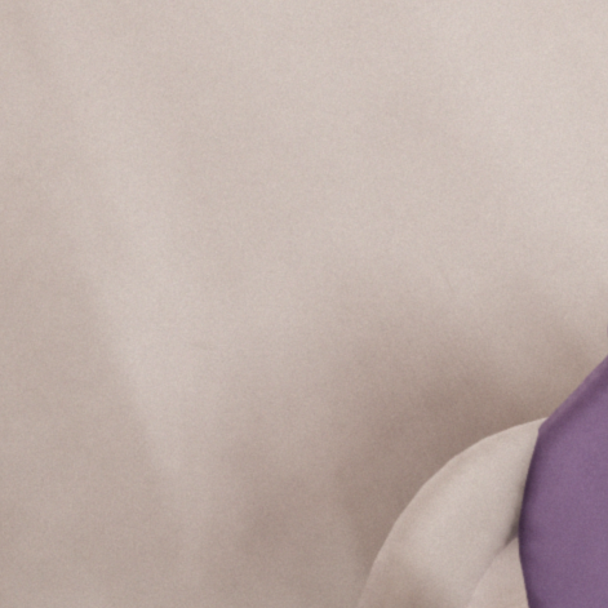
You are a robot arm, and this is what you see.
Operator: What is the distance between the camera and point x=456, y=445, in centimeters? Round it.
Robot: Estimated at 21 centimeters.
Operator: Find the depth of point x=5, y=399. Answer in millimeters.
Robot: Point x=5, y=399 sits about 185 millimeters away.
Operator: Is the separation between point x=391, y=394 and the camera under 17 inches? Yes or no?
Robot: yes
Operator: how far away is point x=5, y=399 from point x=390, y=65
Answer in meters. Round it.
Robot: It comes to 0.19 meters.
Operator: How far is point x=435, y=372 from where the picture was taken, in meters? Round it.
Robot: Looks like 0.22 meters.
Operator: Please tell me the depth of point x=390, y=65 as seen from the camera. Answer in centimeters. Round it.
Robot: It's 27 centimeters away.
